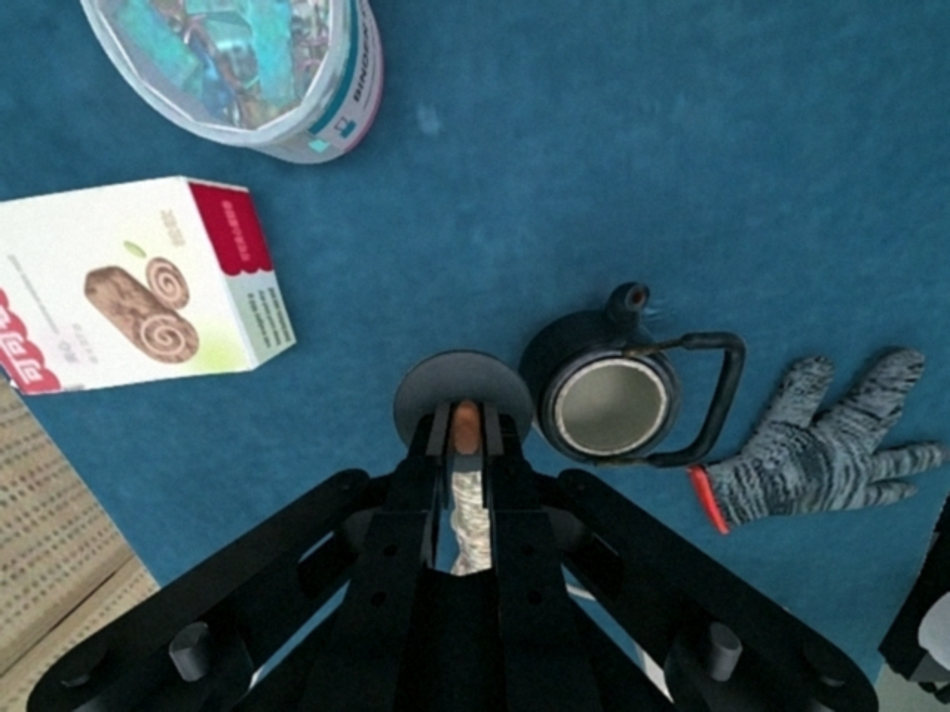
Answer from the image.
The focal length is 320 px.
Q1. Determine, in the wrist camera frame, whether the TCP must shift up or down to point straight at the grey glove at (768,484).
A1. down

Q2. Determine, in the wrist camera frame, whether the TCP must shift up or down to point straight at the clear round tub at (325,140).
A2. up

Q3. Looking at the gripper, is the black teapot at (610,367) off to its left or its right?
A3. right

Q4. Relative to where the hand is now, is the grey glove left or right?
A4. right

Q5. Estimate how far the clear round tub at (325,140) sits to the left or right of the gripper tips.
A5. 2.8 inches left

